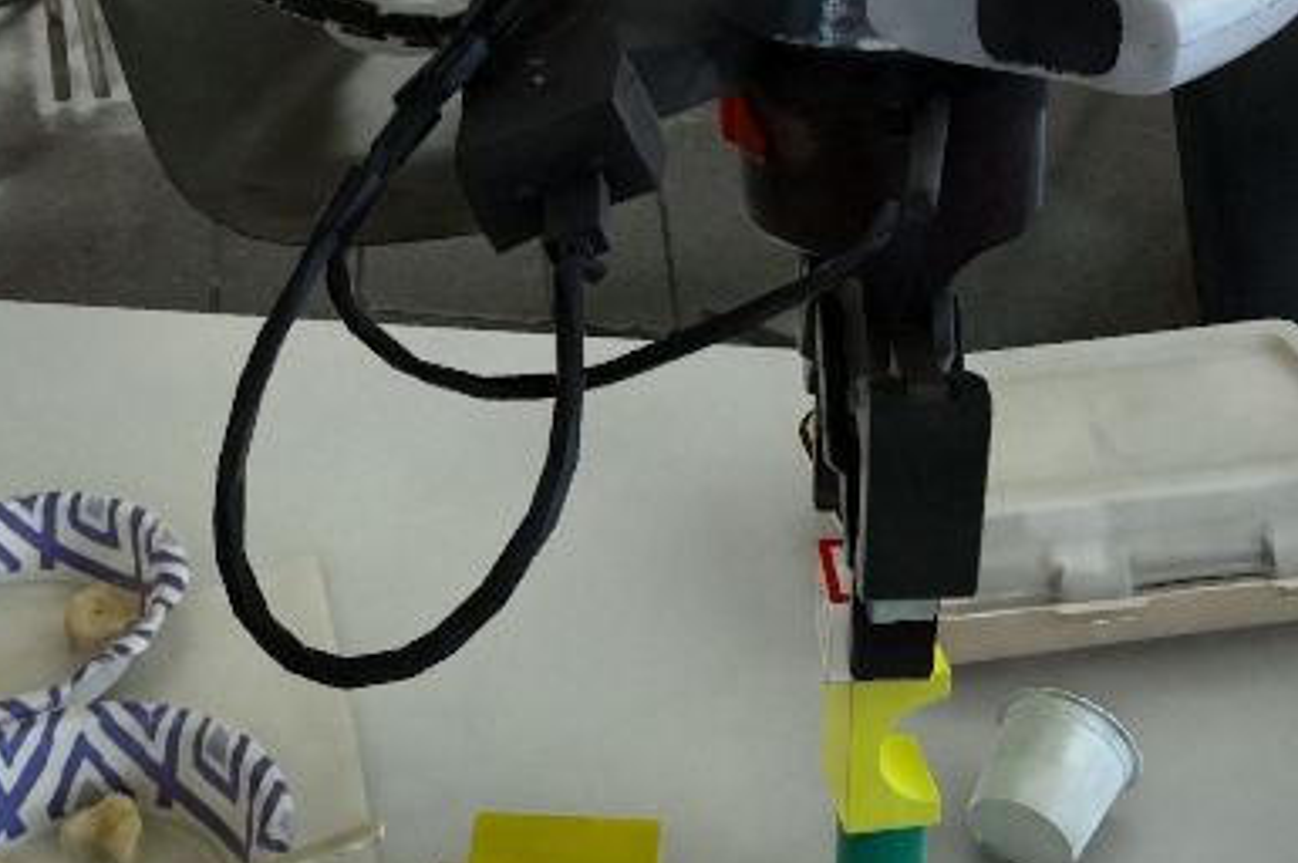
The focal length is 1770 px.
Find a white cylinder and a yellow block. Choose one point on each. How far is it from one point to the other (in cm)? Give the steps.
White cylinder: at (1029, 810), depth ≈ 58.1 cm
Yellow block: at (564, 851), depth ≈ 56.3 cm
Offset across the image ≈ 15.3 cm
Depth offset = 58.1 - 56.3 = 1.8 cm
Straight-line distance = √(offset across the image² + depth offset²) = √(15.3² + 1.8²) = 15.4 cm
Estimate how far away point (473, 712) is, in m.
0.689
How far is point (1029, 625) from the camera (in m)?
0.670
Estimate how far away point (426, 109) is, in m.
0.383
